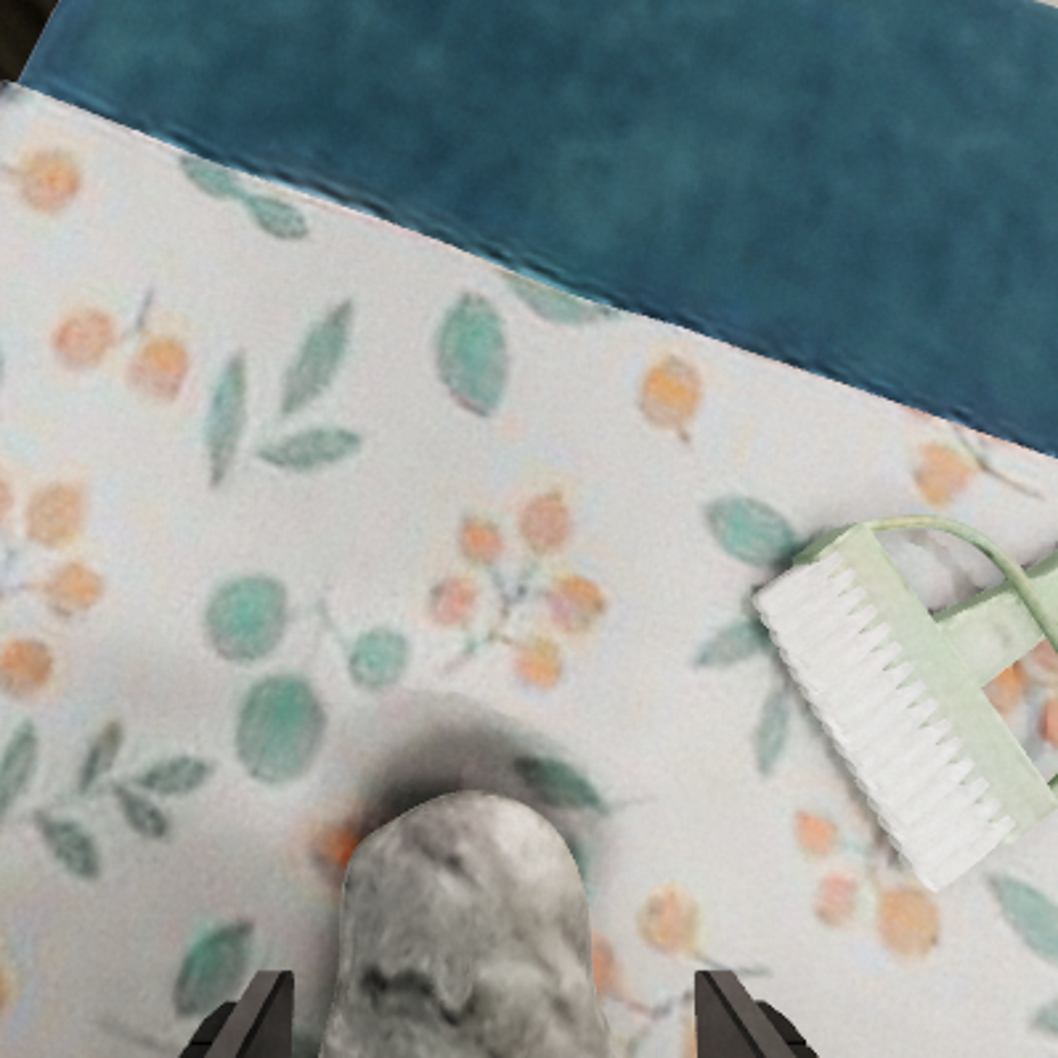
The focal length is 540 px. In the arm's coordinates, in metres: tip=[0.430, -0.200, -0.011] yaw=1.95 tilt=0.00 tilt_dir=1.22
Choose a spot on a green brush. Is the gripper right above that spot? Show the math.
Green brush: at (905, 741)
Where the gripper would land: (490, 944)
Offset right in the image ≈ 0.128 m
Offset up in the image ≈ 0.046 m
Image right, in the arm's axes = (cos(yaw), sin(yaw)) = (cos(1.95), sin(1.95)) = (-0.370, 0.929)
Image up, in the arm's axes = (-sin(yaw), cos(yaw)) = (-0.929, -0.370)
Move = offset right · image right + offset up · image up = 0.128 · (-0.370, 0.929) + 0.046 · (-0.929, -0.370) = (-0.090, 0.102) m
Goal = tip + move = (0.430, -0.200) + (-0.090, 0.102) = (0.340, -0.098) m
Distance to move = √((-0.090)² + 0.102²) = 0.136 m
Lined up (within 0.02 m)? 0.136 ≥ 0.02, so no
